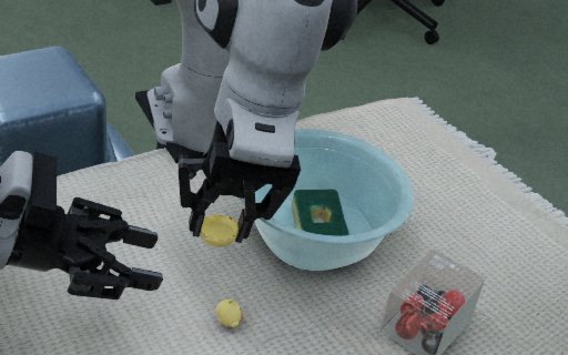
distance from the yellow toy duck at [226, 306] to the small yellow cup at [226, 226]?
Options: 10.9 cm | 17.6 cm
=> 10.9 cm
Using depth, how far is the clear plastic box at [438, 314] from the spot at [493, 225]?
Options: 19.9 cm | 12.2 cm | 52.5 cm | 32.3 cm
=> 32.3 cm
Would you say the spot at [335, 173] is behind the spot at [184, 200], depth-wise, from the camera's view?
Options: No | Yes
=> Yes
